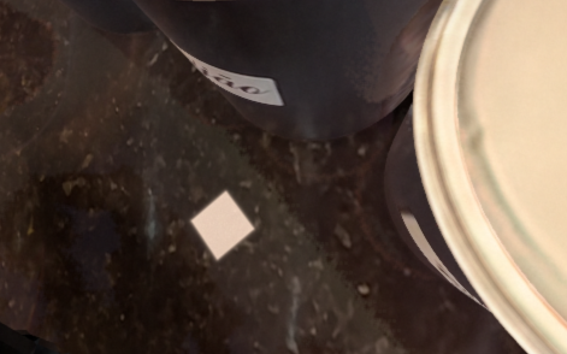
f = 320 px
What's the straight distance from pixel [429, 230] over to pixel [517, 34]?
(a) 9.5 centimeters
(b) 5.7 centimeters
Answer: (b)
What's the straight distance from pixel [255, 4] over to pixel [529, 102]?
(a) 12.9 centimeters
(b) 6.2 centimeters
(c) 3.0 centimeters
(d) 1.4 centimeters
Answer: (b)
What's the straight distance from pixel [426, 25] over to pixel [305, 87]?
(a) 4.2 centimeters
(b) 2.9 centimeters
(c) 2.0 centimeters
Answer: (a)
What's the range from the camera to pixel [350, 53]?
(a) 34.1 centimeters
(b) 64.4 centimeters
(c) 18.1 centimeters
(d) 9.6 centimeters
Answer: (d)
